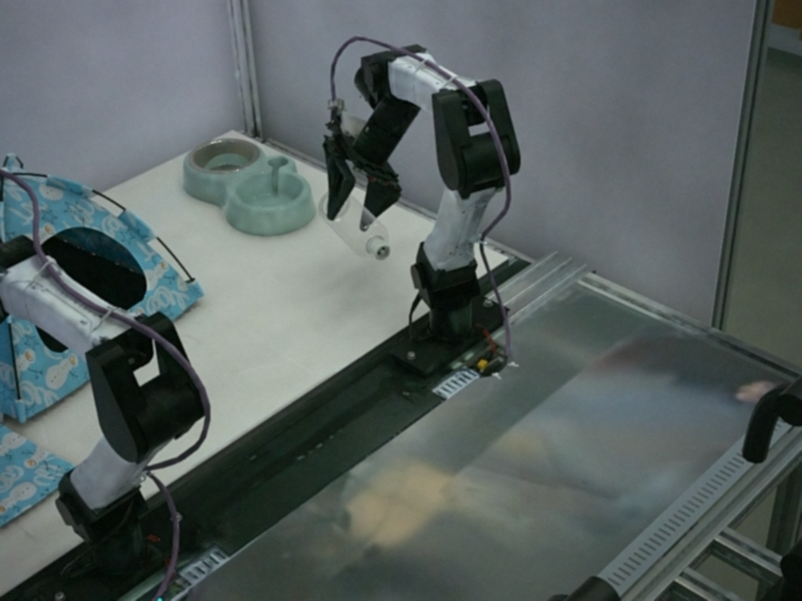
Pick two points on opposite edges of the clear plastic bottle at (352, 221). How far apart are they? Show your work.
Physical size ≈ 5.6 cm
Edges: (339, 235), (366, 209)
Size in pixels = √((366 − 339)² + (235 − 209)²) = 37 px
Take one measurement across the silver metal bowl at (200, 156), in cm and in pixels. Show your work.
Physical size ≈ 13.3 cm
Edges: (187, 156), (259, 156)
Size in pixels = 259 − 187 = 72 px
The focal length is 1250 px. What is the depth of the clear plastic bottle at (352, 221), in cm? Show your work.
Distance from the camera = focal length × physical size / size in pixels = 1250 × 5.6 / 37 = 189.2 cm
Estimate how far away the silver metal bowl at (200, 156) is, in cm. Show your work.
Distance from the camera = focal length × physical size / size in pixels = 1250 × 13.3 / 72 = 230.9 cm
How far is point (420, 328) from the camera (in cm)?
197.6
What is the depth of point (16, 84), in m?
2.120
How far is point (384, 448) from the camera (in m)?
1.721
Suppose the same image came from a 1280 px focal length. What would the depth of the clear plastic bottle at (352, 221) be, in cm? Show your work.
Distance from the camera = focal length × physical size / size in pixels = 1280 × 5.6 / 37 = 193.7 cm
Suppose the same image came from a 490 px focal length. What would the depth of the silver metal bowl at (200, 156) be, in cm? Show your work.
Distance from the camera = focal length × physical size / size in pixels = 490 × 13.3 / 72 = 90.5 cm
